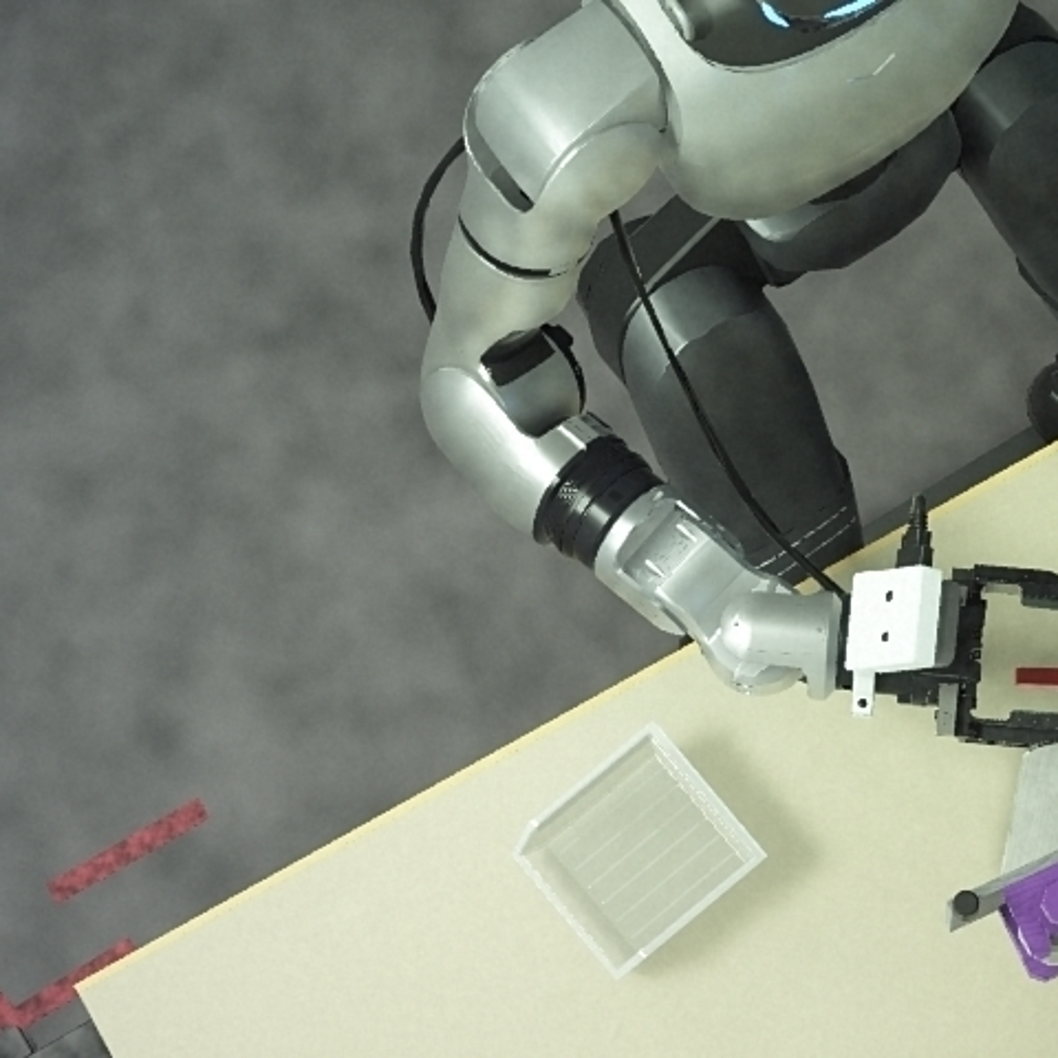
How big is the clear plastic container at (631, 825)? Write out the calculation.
Actual size ≈ 10.4 cm
Opposite edges: (560, 912), (709, 788)
Size in the image = √((709 - 560)² + (912 - 788)²) = 194 px
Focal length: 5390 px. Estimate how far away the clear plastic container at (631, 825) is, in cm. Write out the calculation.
Distance = focal length × actual size / size in the image = 5390 × 10.4 / 194 = 288.9 cm
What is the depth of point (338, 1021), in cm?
283.1
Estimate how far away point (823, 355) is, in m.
3.691
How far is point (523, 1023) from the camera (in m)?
2.830
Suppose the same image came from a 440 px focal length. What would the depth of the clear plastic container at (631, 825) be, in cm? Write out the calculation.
Distance = focal length × actual size / size in the image = 440 × 10.4 / 194 = 23.6 cm
